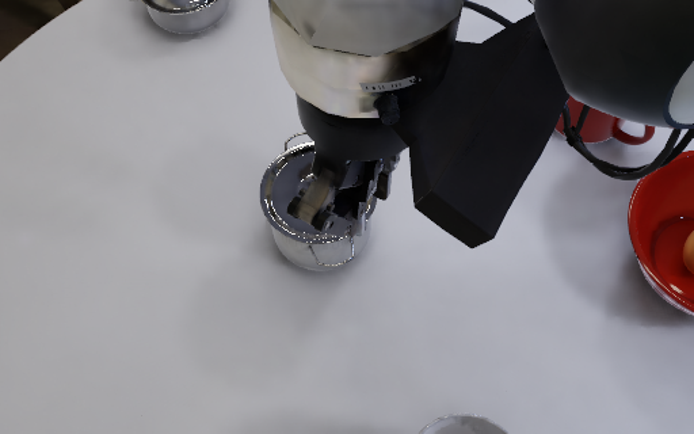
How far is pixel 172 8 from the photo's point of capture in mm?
742

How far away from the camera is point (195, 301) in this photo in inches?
24.78

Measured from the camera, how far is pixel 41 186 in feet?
2.26

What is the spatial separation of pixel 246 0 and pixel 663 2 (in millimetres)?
653

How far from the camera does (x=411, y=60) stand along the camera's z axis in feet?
1.00

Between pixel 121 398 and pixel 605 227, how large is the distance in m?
0.45

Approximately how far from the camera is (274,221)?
1.923ft

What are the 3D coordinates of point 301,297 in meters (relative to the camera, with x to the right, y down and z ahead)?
(-0.040, 0.071, 0.629)

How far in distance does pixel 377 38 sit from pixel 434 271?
0.38 meters

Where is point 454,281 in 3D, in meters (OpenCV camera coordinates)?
(0.096, 0.057, 0.633)

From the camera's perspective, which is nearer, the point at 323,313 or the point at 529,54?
the point at 529,54

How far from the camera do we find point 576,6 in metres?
0.22

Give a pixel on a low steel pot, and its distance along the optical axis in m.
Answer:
(194, 26), 0.761 m

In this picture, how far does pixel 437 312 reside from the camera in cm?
62.0

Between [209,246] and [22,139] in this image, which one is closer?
[209,246]

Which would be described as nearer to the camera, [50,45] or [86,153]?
[86,153]

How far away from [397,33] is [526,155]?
9.0cm

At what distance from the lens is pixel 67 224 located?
26.31 inches
